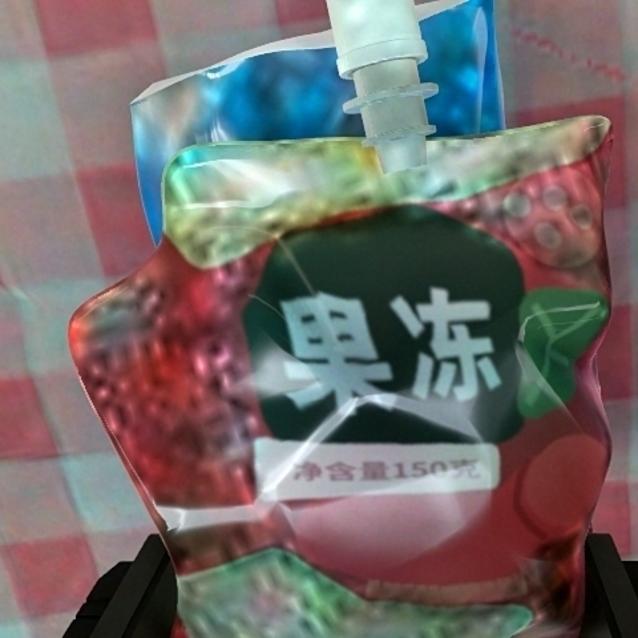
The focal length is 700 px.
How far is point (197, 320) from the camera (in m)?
0.121
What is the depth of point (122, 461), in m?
0.121
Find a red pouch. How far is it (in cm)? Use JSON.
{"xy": [282, 391], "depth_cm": 11.7}
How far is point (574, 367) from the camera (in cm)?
12.9
